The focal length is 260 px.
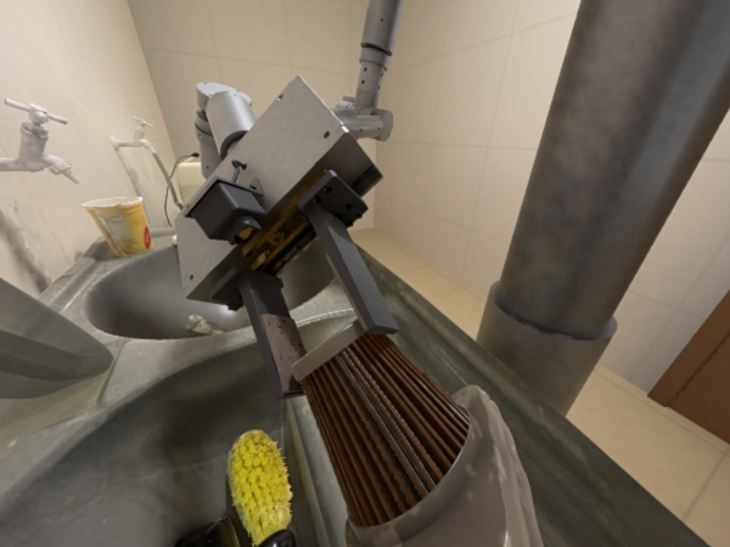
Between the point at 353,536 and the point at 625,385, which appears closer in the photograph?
the point at 353,536

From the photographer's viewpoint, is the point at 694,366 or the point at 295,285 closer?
the point at 295,285

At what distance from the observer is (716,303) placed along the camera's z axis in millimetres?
974

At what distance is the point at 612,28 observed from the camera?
211mm

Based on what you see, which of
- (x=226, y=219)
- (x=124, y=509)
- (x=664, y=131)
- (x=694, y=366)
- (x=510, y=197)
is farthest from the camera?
(x=510, y=197)

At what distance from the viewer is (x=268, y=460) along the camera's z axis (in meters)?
0.355

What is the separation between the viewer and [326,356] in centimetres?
11.0

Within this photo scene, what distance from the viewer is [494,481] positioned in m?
0.086

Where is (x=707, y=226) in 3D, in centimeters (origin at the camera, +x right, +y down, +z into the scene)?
(128.4, -17.7, 95.4)

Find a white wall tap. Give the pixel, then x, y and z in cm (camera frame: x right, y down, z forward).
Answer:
[31, 136], at (-50.4, -20.7, 40.1)

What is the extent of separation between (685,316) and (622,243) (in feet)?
4.403

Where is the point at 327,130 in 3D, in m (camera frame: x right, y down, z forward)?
(-0.021, -0.079, 0.144)

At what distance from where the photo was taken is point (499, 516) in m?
0.075

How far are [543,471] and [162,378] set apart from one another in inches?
16.39

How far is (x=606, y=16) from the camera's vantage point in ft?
0.701

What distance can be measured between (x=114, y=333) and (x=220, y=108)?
1.639 ft

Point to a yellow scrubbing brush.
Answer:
(264, 463)

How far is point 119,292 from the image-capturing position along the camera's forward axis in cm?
55.7

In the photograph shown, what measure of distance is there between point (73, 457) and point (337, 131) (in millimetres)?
391
